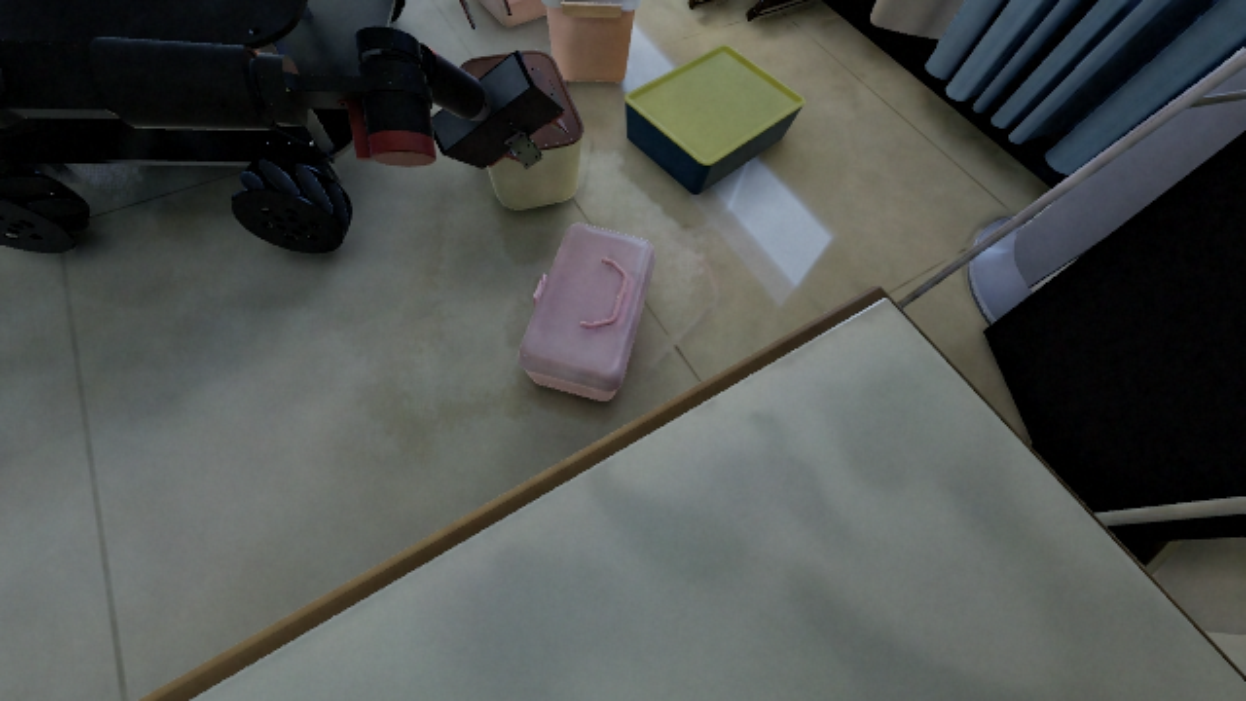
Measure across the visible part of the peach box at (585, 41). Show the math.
Physical size ~ 16.3 cm
Opposite edges: (551, 41), (630, 41)
Apparent size = 630 - 551 = 79 px
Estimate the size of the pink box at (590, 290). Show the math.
Physical size ~ 25.6 cm
Opposite edges: (563, 391), (608, 229)
Apparent size = sqrt((608 - 563)**2 + (391 - 229)**2) = 168 px
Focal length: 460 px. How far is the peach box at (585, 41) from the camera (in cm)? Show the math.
Depth = focal length * physical size / apparent size = 460 * 16.3 / 79 = 94.9 cm
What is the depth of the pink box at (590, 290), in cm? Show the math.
Depth = focal length * physical size / apparent size = 460 * 25.6 / 168 = 70.1 cm
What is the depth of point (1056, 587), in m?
0.229
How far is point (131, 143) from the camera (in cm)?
68.9
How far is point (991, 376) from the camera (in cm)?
78.2
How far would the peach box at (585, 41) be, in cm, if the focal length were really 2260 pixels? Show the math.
Depth = focal length * physical size / apparent size = 2260 * 16.3 / 79 = 466.3 cm
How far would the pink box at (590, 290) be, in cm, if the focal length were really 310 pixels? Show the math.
Depth = focal length * physical size / apparent size = 310 * 25.6 / 168 = 47.2 cm
